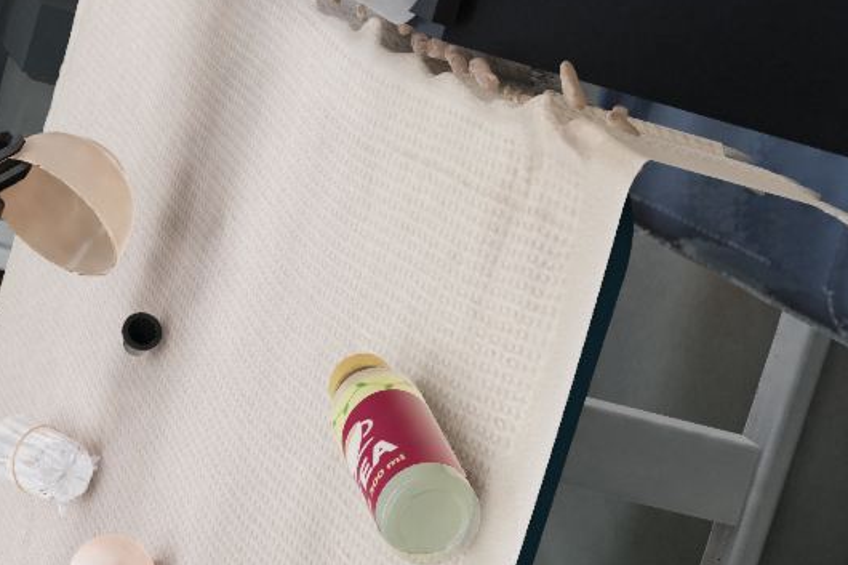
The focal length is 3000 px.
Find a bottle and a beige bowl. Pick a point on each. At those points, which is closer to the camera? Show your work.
Bottle: pixel (383, 423), depth ≈ 158.3 cm
Beige bowl: pixel (68, 218), depth ≈ 220.2 cm
Comparison: 158.3 < 220.2
Answer: bottle
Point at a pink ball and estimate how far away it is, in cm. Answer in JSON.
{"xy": [103, 562], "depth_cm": 205.2}
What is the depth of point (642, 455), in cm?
280.3
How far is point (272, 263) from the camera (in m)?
1.996
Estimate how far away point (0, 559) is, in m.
2.560
